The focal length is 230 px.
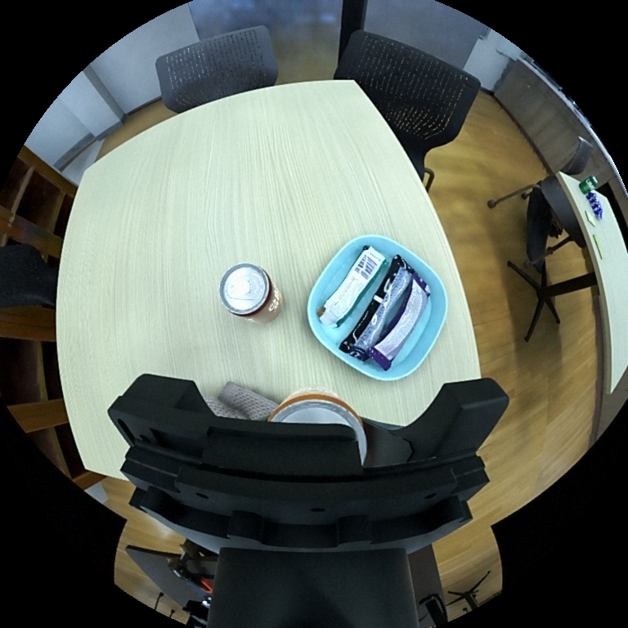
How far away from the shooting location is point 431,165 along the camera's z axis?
1.15 metres

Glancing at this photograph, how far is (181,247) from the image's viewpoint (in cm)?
34.4

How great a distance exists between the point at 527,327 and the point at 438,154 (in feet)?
4.24

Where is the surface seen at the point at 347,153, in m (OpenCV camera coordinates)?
(0.065, -0.309, 0.369)

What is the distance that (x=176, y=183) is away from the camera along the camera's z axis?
363 mm

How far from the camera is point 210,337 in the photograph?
32.4cm

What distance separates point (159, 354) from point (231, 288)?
21.3 cm

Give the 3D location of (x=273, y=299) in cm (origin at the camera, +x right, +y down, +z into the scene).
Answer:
(-4.5, -1.6, 25.2)

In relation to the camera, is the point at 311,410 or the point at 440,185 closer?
the point at 311,410

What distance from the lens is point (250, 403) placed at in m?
0.29

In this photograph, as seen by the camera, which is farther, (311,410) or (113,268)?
(113,268)

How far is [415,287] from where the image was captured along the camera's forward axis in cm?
30.7

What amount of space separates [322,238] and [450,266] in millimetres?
220

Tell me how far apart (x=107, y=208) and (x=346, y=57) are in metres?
0.83

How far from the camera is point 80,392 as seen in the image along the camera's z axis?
1.003ft

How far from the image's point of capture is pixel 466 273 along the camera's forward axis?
3.504 ft
